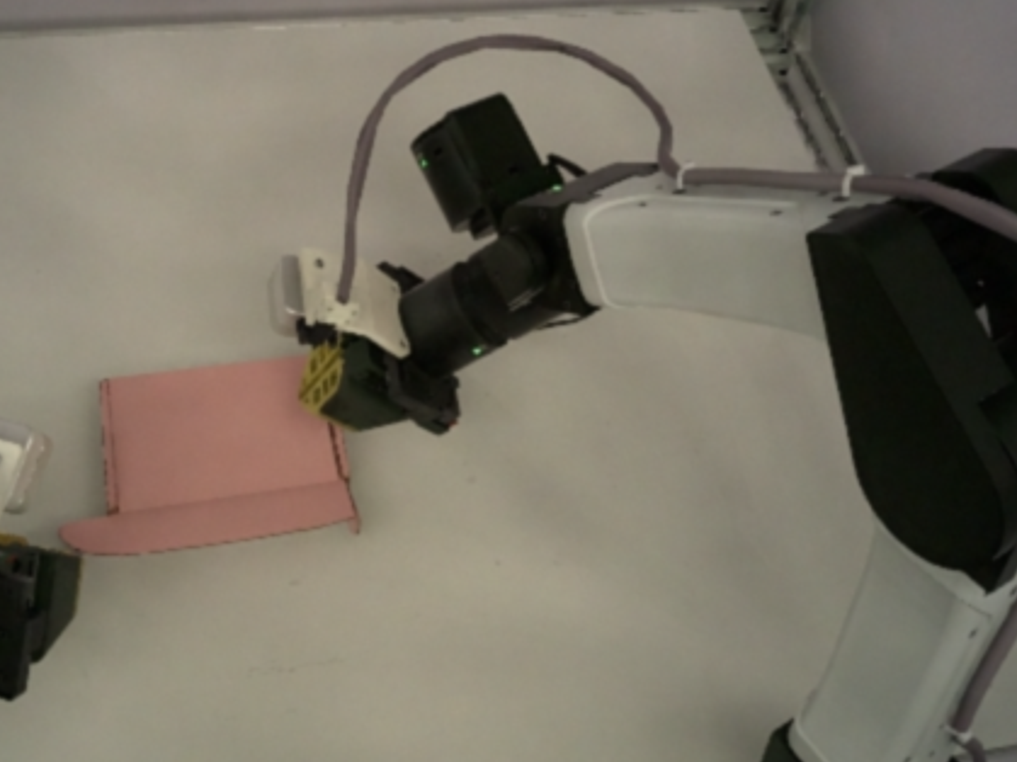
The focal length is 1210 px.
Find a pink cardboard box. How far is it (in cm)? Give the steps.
Position in the image: (214, 428)
Endpoints: (104, 465), (344, 443)
Size in the image = √((344 − 104)² + (465 − 443)²) = 241 px
Real size ≈ 15.4 cm
Depth = focal length × real size / size in the image = 1210 × 15.4 / 241 = 77.3 cm
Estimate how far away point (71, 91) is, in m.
1.010
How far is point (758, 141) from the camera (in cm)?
106.0
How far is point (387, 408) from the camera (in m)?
0.743
